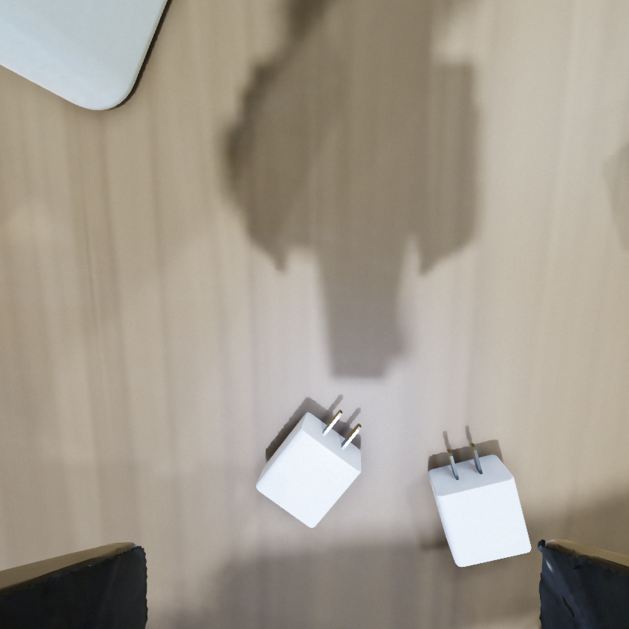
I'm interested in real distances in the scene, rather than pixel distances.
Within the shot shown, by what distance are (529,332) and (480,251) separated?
5.2cm

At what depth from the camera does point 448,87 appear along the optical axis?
17.8cm

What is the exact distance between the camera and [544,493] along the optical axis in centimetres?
19.1

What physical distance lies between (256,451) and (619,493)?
0.211 metres

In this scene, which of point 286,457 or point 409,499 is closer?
point 286,457

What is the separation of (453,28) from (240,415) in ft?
0.749

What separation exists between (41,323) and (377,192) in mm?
205

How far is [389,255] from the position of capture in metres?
0.189

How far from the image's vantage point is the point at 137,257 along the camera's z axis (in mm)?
205

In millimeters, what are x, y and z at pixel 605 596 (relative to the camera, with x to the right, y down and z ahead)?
(36, 35, 40)

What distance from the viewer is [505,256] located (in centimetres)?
18.2

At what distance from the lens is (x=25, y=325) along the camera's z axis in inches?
8.53

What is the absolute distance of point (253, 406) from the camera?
0.206 m

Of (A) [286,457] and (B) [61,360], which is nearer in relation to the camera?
(A) [286,457]

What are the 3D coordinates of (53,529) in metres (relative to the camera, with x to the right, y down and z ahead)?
(-0.165, 0.138, 0.229)

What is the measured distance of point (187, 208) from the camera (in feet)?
0.653
